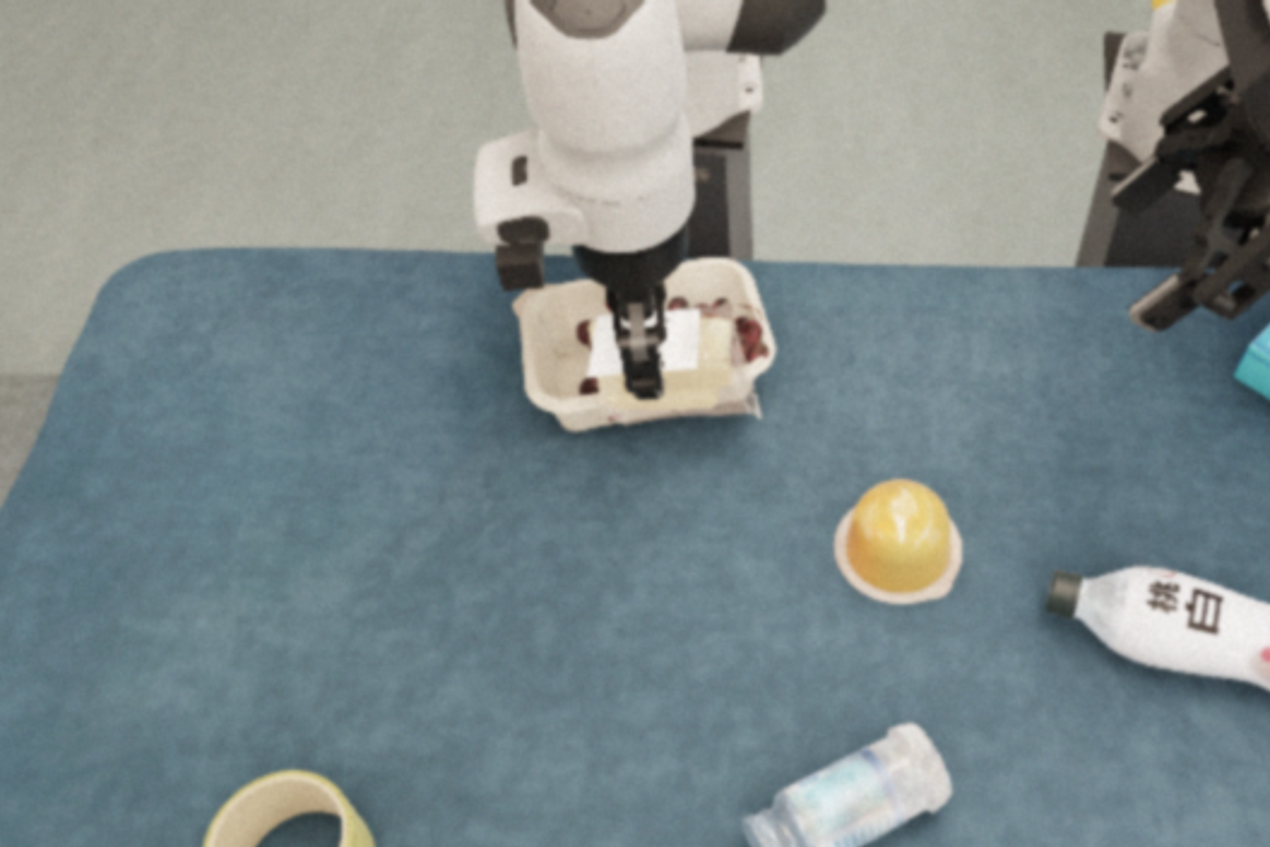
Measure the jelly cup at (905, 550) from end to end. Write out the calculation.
Actual size ~ 9.1 cm
Opposite edges: (857, 503), (947, 592)
Size in the image = sqrt((947 - 857)**2 + (592 - 503)**2) = 127 px
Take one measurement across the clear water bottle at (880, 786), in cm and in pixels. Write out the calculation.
Actual size ~ 9.2 cm
Opposite edges: (806, 825), (940, 755)
Size in the image = sqrt((940 - 806)**2 + (825 - 755)**2) = 151 px
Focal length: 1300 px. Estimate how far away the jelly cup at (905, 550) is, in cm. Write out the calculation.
Distance = focal length * actual size / size in the image = 1300 * 9.1 / 127 = 93.1 cm
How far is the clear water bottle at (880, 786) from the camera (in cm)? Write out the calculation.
Distance = focal length * actual size / size in the image = 1300 * 9.2 / 151 = 79.2 cm
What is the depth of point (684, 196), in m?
0.762
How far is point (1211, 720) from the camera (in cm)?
85.5
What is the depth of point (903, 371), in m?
1.032
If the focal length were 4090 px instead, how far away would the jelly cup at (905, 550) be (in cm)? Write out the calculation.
Distance = focal length * actual size / size in the image = 4090 * 9.1 / 127 = 293.1 cm
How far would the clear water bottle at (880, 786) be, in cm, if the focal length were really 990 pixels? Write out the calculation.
Distance = focal length * actual size / size in the image = 990 * 9.2 / 151 = 60.3 cm
